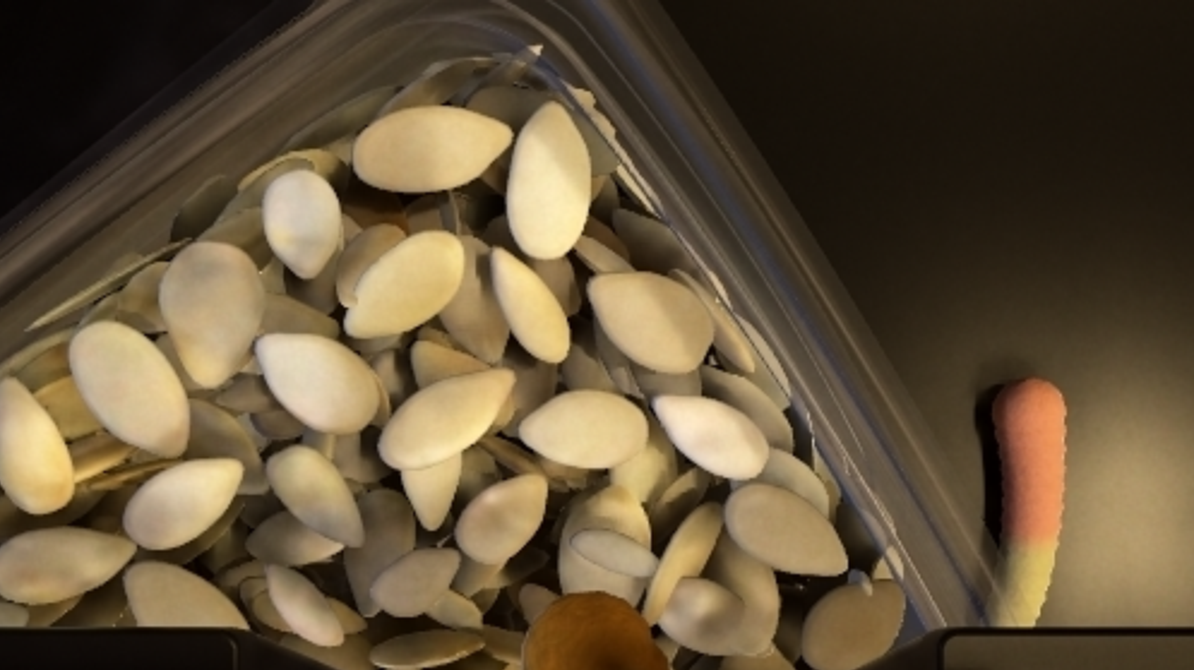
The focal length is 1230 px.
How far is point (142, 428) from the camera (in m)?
0.16
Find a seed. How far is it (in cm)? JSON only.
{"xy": [431, 140], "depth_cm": 14.6}
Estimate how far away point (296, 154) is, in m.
0.16
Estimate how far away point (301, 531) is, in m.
0.17
